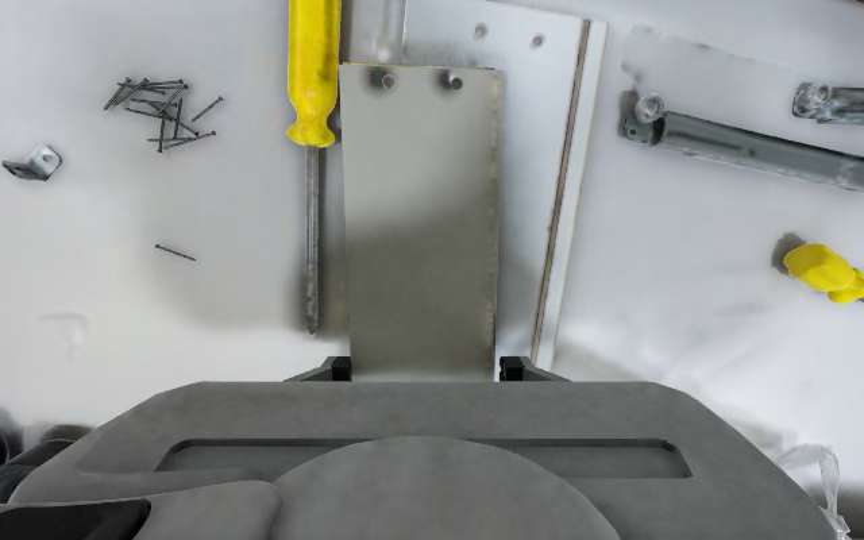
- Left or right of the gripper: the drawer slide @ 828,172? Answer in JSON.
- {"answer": "right"}
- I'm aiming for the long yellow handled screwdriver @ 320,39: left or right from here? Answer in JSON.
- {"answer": "left"}
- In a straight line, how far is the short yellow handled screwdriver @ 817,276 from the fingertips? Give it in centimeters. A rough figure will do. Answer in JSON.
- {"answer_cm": 25}
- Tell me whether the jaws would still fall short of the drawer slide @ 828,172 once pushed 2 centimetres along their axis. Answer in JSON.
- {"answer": true}
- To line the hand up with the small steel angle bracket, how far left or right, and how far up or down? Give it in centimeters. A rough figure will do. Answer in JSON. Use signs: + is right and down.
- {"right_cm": -21, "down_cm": -11}
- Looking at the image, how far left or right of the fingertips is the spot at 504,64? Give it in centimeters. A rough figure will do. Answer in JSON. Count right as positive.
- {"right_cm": 4}
